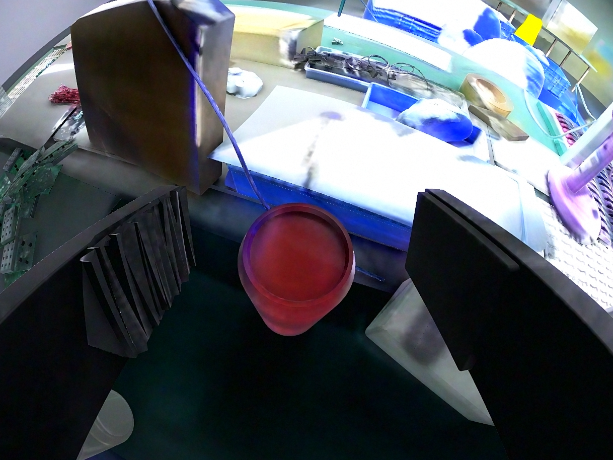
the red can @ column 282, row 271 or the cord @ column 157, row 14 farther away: cord
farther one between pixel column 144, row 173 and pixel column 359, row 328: pixel column 144, row 173
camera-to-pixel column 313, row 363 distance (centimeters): 23.9
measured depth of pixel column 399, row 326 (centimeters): 20.8
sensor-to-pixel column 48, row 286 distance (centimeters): 2.8
